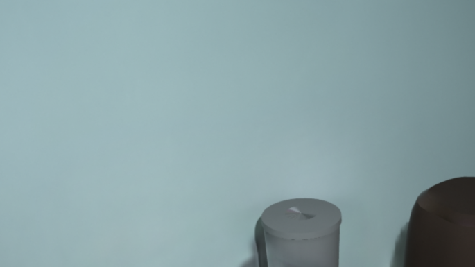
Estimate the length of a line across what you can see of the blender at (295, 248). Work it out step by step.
True span ≈ 13.5 cm
Opposite edges: (266, 248), (338, 248)
Apparent span = 338 − 266 = 72 px
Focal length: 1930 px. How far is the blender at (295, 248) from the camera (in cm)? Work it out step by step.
Depth = focal length × true span / apparent span = 1930 × 13.5 / 72 = 361.9 cm
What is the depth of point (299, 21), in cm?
361.1
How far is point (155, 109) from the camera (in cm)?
347.6
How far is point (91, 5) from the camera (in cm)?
332.6
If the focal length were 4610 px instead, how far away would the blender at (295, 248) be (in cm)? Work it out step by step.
Depth = focal length × true span / apparent span = 4610 × 13.5 / 72 = 864.4 cm
